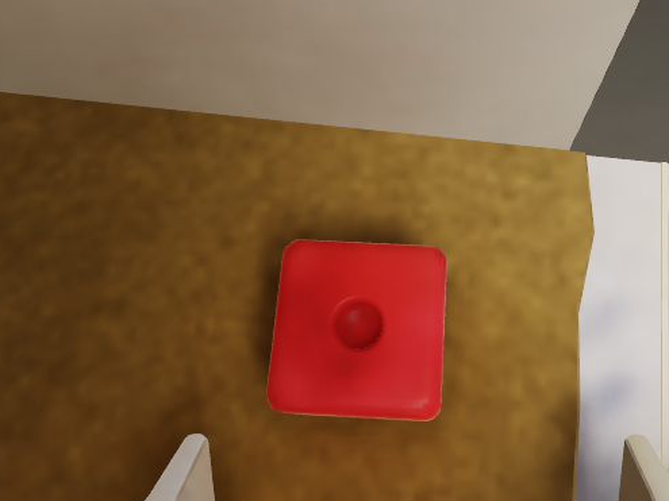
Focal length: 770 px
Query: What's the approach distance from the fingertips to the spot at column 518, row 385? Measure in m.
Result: 0.028
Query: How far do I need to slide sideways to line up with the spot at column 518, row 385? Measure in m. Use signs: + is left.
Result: -0.023
